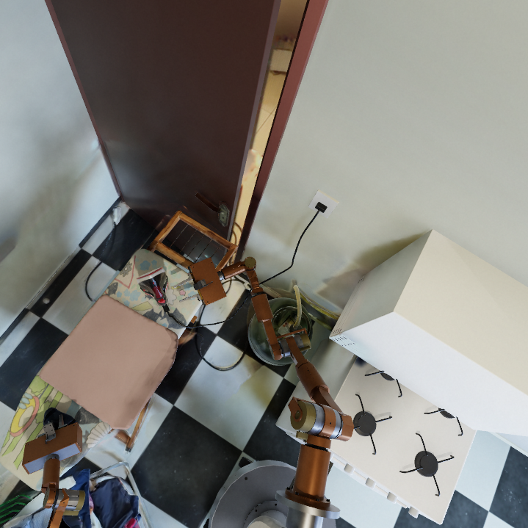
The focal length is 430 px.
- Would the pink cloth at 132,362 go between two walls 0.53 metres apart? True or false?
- True
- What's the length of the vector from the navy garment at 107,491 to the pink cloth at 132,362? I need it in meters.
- 0.68 metres
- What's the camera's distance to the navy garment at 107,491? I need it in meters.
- 1.78 metres
